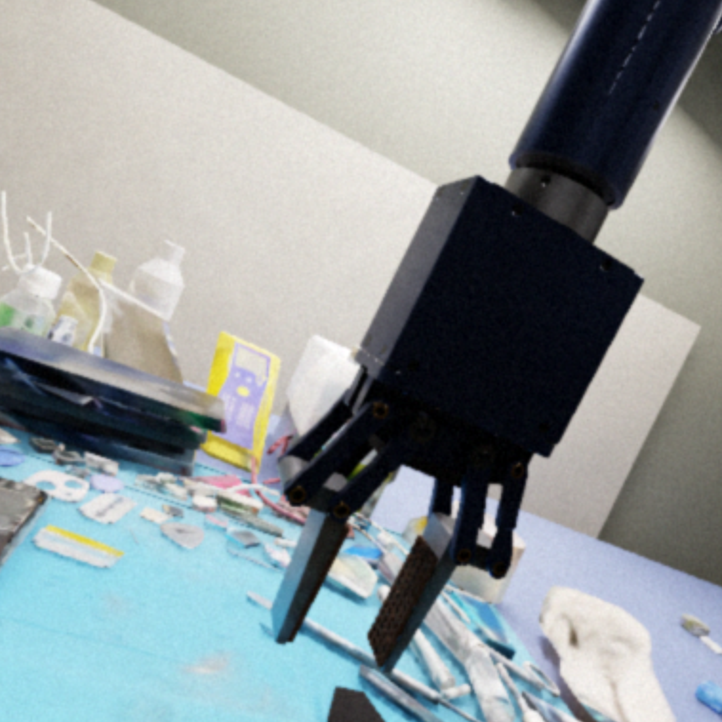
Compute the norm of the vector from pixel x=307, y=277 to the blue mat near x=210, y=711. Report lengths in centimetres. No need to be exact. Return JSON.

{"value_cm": 62}

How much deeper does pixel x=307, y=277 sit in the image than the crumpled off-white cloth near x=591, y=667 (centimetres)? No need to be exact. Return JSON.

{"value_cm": 41}

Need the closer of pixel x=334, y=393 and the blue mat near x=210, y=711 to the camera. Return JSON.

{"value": "blue mat near x=210, y=711"}

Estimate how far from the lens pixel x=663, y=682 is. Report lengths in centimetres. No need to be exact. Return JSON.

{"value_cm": 48}

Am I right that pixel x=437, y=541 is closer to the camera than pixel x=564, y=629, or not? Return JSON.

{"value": true}

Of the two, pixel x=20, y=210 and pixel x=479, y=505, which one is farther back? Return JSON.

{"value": "pixel x=20, y=210"}

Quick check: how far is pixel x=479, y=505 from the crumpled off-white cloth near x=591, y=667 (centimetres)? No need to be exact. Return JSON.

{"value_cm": 25}

